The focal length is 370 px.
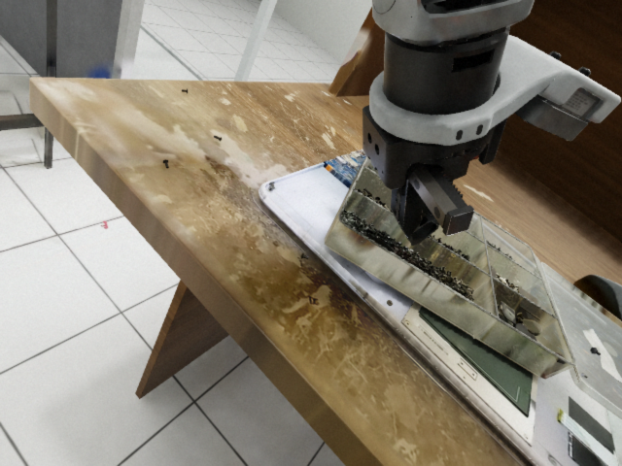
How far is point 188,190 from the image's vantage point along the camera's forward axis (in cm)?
25.1

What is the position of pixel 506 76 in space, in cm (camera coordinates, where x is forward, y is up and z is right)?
(16.5, 7.0, 8.8)

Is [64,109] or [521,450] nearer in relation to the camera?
[521,450]

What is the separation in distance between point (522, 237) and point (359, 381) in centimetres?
38.6

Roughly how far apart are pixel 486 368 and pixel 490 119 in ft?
0.566

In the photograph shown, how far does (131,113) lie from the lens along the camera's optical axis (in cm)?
28.4

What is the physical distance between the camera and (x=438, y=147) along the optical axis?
0.539 feet

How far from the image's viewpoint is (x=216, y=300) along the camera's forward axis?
214 mm

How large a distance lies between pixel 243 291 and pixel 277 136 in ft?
0.664

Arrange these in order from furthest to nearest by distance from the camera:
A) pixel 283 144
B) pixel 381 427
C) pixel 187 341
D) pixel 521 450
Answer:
pixel 187 341, pixel 283 144, pixel 521 450, pixel 381 427

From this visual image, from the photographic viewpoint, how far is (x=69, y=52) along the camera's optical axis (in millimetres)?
1309

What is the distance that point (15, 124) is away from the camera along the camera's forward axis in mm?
1022

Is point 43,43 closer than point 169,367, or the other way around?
point 169,367

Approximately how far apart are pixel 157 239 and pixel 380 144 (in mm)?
146

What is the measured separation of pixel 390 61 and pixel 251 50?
1609mm

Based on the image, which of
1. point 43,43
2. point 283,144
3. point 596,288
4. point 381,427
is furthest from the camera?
point 43,43

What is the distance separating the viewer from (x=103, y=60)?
3.997 ft

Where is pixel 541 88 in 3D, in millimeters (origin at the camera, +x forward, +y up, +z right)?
(161, 63, 101)

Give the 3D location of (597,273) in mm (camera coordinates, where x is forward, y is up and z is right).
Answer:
(526, -57, 408)

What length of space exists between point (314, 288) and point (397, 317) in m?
0.060

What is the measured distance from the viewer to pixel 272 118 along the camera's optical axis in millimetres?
391

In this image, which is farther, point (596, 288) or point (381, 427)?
point (596, 288)

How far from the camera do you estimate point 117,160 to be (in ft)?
0.788
